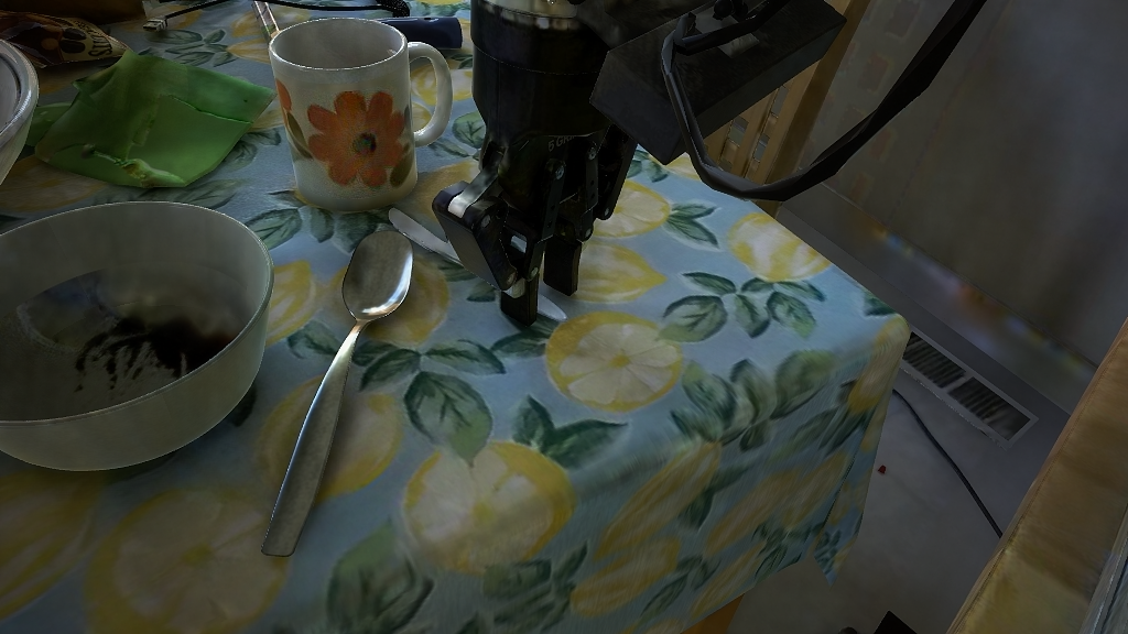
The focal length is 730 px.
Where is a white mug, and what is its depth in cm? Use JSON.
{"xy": [366, 89], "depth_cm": 43.8}
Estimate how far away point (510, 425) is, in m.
0.364
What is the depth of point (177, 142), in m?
0.521
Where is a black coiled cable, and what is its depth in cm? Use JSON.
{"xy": [402, 12], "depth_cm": 71.8}
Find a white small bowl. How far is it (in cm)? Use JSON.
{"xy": [138, 325], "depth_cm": 38.6}
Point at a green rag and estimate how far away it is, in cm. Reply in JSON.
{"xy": [137, 113], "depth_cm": 52.2}
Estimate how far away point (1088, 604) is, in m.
0.306
